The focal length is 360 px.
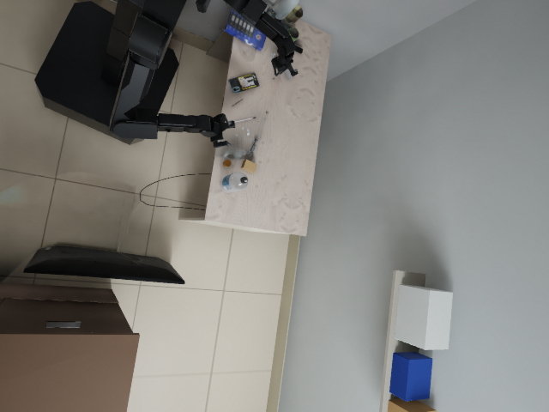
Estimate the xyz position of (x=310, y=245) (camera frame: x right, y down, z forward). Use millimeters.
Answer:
(260, 284, 2581)

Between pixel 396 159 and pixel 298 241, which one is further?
pixel 298 241

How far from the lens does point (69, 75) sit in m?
1.93

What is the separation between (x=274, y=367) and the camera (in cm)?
270.4

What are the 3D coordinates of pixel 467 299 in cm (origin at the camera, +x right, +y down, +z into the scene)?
(81.5, 39.2, 152.4)

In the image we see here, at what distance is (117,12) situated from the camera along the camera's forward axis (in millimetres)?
1359

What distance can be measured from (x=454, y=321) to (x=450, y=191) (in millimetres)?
578

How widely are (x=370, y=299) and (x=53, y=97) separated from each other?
6.570 feet

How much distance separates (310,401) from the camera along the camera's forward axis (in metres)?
2.29

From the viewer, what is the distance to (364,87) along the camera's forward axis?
2369mm

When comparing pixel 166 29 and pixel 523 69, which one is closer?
pixel 166 29

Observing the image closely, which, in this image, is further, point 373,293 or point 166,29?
point 373,293

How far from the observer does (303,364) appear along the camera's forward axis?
242.1cm

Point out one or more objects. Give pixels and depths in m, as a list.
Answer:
- clear bottle (232, 186): 1.670 m
- black flat panel (69, 257): 1.895 m
- opened smartphone (247, 84): 1.882 m

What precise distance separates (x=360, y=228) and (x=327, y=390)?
0.99m

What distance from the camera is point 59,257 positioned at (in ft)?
6.03

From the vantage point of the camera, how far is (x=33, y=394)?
3.815 feet

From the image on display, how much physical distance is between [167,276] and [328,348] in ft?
3.51
